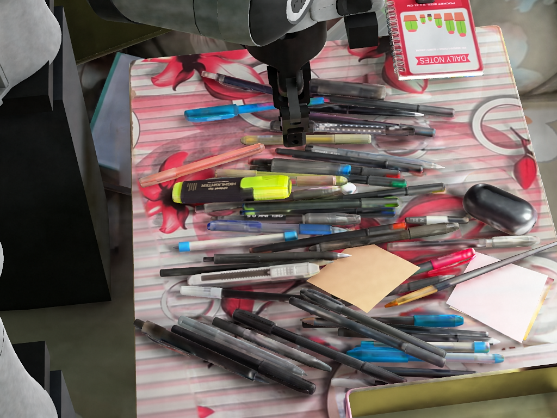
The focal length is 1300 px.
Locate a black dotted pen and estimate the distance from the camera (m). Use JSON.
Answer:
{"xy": [350, 127], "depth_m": 1.387}

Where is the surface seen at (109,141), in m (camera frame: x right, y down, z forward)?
(-0.216, -0.086, 1.669)

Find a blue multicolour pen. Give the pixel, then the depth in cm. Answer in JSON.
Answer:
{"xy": [259, 107], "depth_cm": 141.0}

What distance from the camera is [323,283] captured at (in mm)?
1264

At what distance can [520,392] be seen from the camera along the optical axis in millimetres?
1179

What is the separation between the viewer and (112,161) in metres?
1.659

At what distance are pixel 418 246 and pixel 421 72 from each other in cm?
22.4

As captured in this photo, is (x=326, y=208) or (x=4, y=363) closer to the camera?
(x=4, y=363)

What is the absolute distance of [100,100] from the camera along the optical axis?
1690mm

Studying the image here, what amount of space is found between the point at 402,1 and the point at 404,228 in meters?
0.304

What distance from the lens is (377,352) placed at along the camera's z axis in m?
1.209

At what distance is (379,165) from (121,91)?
468 mm

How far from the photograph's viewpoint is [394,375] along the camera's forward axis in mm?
1186

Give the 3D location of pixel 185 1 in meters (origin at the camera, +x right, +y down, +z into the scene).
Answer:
(-0.070, -0.156, 0.979)

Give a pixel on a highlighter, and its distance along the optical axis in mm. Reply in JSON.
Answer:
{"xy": [228, 194], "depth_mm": 1325}

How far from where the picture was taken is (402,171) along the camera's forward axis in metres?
1.357

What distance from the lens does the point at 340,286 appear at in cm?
125.9

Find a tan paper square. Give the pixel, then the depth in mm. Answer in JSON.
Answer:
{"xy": [370, 281], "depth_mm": 1259}

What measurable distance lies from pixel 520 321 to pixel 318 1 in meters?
0.372

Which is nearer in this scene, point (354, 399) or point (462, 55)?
point (354, 399)

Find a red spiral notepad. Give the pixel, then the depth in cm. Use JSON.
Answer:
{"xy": [443, 29], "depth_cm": 145.0}

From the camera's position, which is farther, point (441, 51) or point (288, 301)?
point (441, 51)
